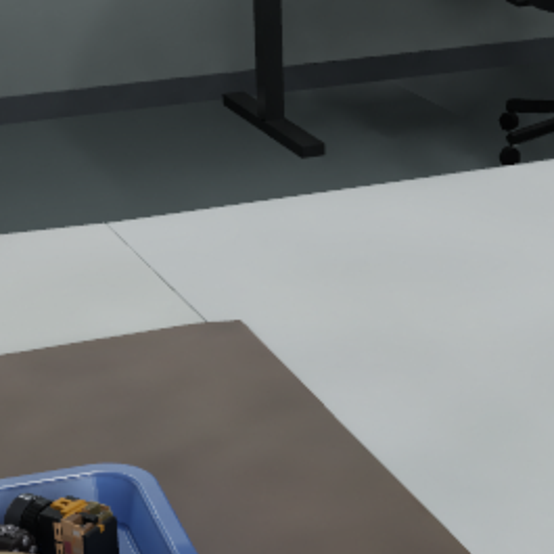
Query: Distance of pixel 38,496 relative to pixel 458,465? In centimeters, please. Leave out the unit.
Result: 28.8
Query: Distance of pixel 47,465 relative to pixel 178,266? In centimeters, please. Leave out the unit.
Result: 42.7
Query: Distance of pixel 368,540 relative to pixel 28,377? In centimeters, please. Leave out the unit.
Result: 37.1
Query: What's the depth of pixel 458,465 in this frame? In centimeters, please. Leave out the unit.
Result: 106.1
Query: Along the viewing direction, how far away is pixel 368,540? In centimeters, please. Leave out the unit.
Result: 96.2
